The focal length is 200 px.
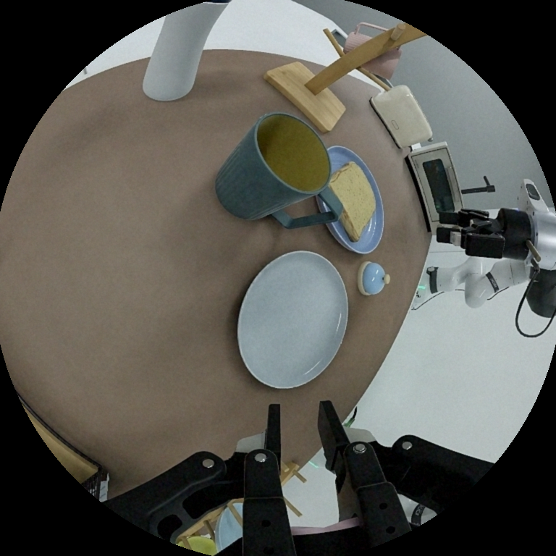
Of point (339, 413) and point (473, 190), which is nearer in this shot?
point (339, 413)

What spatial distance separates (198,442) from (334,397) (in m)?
0.264

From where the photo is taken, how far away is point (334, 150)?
0.284 meters

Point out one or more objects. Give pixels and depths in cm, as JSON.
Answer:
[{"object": "cream toaster", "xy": [407, 122], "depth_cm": 42.1}, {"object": "wooden mug rack", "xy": [326, 108], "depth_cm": 28.3}, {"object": "pale grey plate", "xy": [287, 341], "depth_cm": 25.0}, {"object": "small light blue dome", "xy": [373, 272], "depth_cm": 32.3}, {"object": "white bottle", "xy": [175, 82], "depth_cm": 12.1}, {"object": "dark teal mug", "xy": [261, 182], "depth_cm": 13.4}]

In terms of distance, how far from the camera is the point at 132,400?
143 millimetres

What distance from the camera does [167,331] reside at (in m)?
0.172

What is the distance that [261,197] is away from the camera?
0.153 m

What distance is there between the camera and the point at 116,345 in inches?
5.53

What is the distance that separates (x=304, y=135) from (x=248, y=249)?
5.41 inches

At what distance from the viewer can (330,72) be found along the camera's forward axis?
0.205 meters

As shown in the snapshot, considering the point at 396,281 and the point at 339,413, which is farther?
the point at 396,281

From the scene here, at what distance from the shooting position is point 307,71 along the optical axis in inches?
10.13

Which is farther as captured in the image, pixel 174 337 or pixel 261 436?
pixel 174 337

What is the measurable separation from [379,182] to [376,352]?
422mm

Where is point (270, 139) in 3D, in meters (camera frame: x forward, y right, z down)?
(0.166, -0.008, -0.141)

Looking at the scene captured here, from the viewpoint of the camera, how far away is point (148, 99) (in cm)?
13.2

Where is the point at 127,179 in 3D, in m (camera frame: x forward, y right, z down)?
(0.140, -0.152, -0.099)

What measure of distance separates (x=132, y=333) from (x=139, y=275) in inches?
2.28
